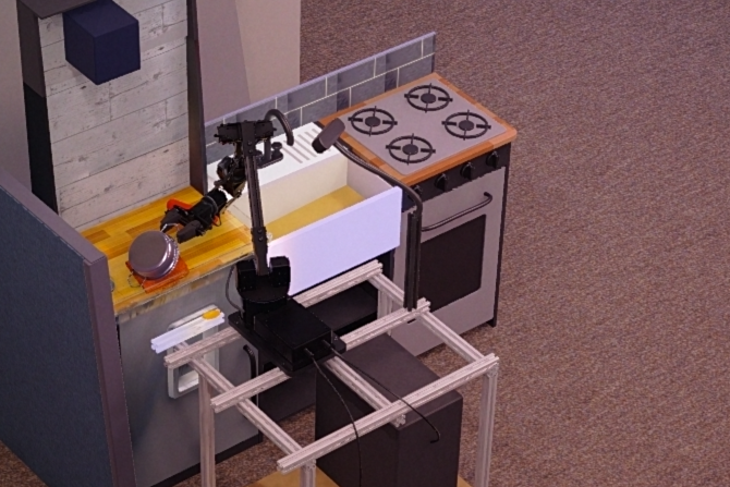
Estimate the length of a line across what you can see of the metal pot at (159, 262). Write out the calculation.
Real size ≈ 9.5 cm
Opposite edges: (153, 230), (153, 280)
Apparent size = 280 − 230 = 50 px
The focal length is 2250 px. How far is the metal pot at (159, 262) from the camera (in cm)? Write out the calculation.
Distance = focal length × real size ÷ apparent size = 2250 × 9.5 ÷ 50 = 427.5 cm
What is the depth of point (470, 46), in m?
5.91
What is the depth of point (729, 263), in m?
5.22
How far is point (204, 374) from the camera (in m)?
4.08
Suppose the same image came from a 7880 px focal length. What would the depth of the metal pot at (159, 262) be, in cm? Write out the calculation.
Distance = focal length × real size ÷ apparent size = 7880 × 9.5 ÷ 50 = 1497.2 cm
